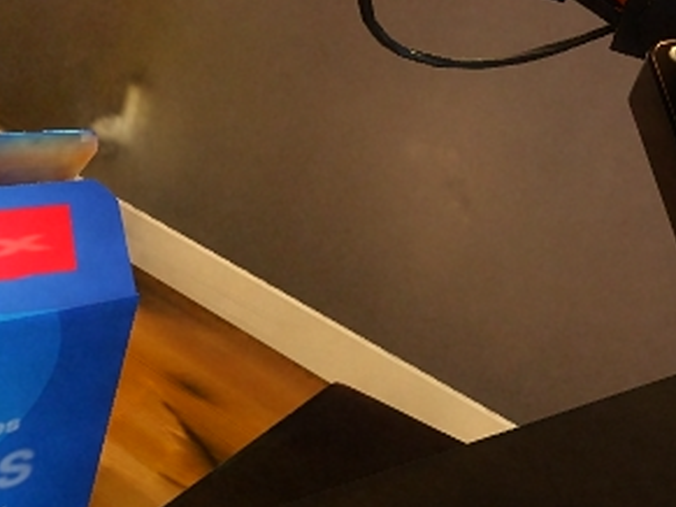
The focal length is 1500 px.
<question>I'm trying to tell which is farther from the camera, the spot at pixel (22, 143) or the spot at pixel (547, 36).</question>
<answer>the spot at pixel (547, 36)</answer>
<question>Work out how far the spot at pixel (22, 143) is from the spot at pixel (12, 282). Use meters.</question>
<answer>roughly 0.03 metres</answer>
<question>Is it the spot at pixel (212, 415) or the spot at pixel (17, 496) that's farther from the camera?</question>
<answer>the spot at pixel (212, 415)</answer>
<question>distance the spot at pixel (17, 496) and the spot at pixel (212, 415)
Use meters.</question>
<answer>roughly 2.03 metres</answer>
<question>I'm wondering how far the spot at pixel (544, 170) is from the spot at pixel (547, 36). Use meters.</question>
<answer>roughly 0.20 metres</answer>
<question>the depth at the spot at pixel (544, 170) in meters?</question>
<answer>roughly 2.26 metres</answer>
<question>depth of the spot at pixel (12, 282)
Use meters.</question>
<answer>roughly 0.30 metres</answer>
